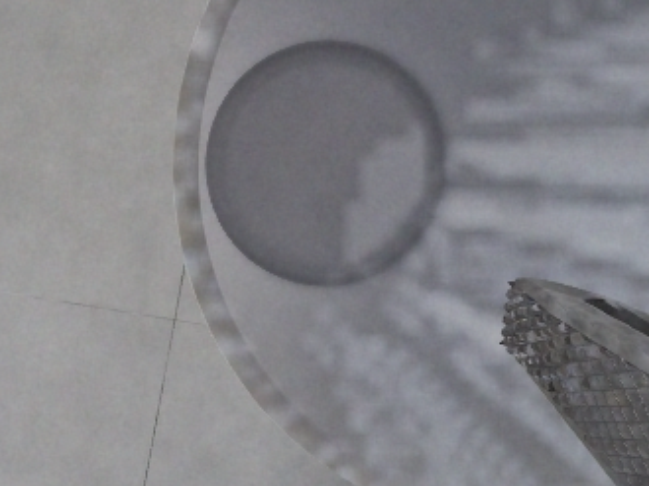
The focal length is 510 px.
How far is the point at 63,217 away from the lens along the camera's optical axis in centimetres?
35.4

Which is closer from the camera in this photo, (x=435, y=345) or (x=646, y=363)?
(x=646, y=363)

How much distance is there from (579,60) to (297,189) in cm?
19.2

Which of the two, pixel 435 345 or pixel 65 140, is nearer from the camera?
pixel 435 345

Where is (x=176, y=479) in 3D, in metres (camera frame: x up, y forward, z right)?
(-0.187, 0.409, -0.121)

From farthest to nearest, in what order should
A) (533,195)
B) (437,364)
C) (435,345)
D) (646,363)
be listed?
(533,195) → (435,345) → (437,364) → (646,363)

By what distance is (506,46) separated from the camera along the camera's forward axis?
1.005 feet

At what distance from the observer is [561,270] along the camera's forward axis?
29.7cm

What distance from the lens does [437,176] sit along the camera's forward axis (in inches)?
16.72

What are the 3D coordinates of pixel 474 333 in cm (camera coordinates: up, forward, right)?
(-4.6, 30.0, 7.4)

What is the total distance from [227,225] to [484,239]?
0.18 meters

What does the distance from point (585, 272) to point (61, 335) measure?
0.34 metres

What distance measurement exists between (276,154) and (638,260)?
22.3 cm

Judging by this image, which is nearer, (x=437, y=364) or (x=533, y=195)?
(x=437, y=364)

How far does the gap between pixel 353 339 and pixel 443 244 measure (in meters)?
0.12

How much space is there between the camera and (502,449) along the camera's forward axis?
0.699 ft

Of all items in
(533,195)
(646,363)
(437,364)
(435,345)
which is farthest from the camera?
(533,195)

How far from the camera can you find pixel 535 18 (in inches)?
10.85

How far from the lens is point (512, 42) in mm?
301

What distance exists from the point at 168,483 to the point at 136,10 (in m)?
0.37

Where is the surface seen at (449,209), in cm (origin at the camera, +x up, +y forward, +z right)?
(2.7, 40.8, 8.7)

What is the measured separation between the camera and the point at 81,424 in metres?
0.38

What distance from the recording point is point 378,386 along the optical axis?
24.7 centimetres
